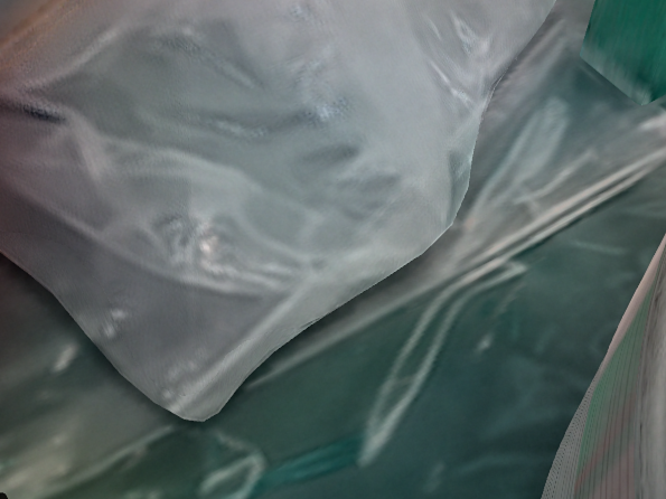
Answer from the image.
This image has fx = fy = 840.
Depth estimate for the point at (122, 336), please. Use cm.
30.3

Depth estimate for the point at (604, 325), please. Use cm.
31.5

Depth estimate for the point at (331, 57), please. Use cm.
31.5

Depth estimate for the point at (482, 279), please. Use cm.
32.7

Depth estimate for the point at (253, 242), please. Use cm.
31.3

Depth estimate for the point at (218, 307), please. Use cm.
30.6

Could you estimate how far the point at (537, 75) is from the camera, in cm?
39.5

